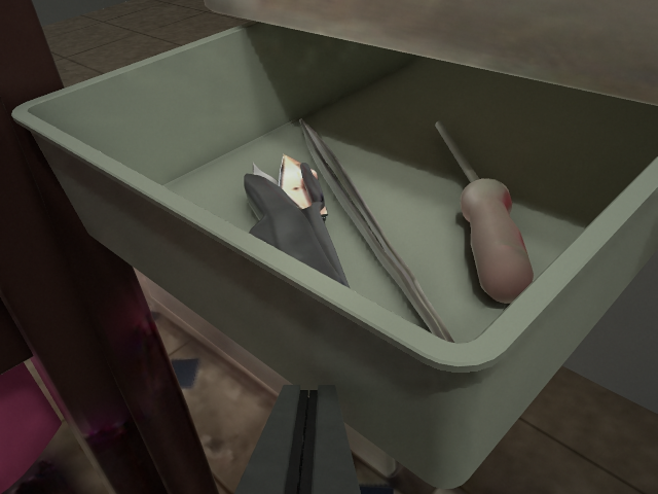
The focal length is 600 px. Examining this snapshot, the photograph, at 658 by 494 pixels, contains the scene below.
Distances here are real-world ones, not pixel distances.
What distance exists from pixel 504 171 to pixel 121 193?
0.162 m

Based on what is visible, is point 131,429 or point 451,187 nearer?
point 451,187

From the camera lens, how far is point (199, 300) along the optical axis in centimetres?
19.7

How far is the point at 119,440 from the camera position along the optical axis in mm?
341

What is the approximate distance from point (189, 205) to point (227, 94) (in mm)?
147

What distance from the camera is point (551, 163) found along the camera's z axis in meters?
0.266

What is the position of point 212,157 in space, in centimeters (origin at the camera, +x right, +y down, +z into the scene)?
(-5.8, -4.4, 29.5)

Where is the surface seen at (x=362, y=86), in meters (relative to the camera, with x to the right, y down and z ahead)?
(0.020, -0.096, 0.356)

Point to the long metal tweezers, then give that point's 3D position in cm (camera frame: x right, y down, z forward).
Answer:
(403,278), at (2.5, 1.0, 19.8)

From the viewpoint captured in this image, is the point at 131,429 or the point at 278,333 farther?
the point at 131,429

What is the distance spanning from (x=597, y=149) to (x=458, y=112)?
7.5cm

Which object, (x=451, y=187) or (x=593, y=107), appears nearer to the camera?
(x=451, y=187)

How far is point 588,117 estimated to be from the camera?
298 millimetres

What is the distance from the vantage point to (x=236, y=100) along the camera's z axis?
0.970 feet

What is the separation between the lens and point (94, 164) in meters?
0.184

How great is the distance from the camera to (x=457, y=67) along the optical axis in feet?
1.209

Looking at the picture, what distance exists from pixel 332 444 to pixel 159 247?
0.346 feet

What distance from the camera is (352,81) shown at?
0.349m
